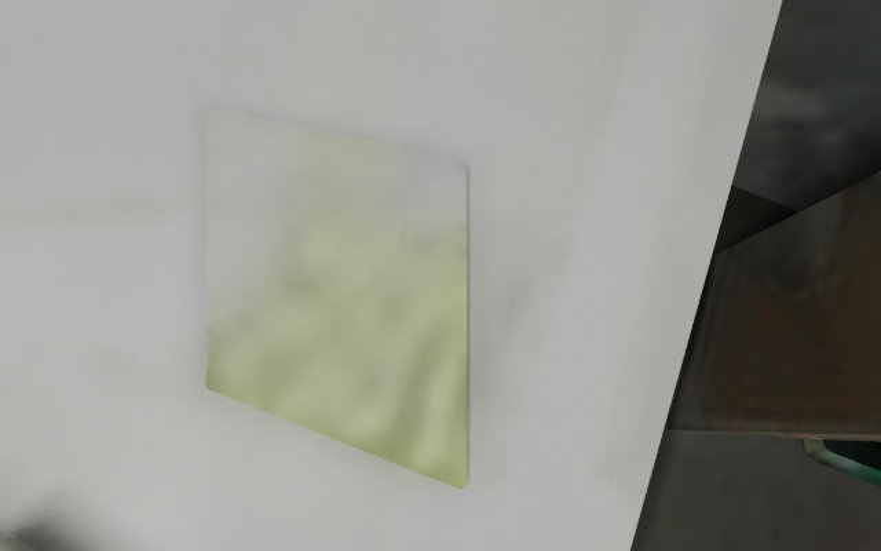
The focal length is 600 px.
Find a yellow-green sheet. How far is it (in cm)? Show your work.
Pixel: (302, 248)
Endpoints: (335, 134), (335, 440)
Apparent size = 440 - 134 = 306 px
Physical size: about 8.4 cm
Distance from the camera = focal length * physical size / apparent size = 600 * 8.4 / 306 = 16.5 cm
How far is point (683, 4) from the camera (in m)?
0.199
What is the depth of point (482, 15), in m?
0.190
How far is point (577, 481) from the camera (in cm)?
15.9
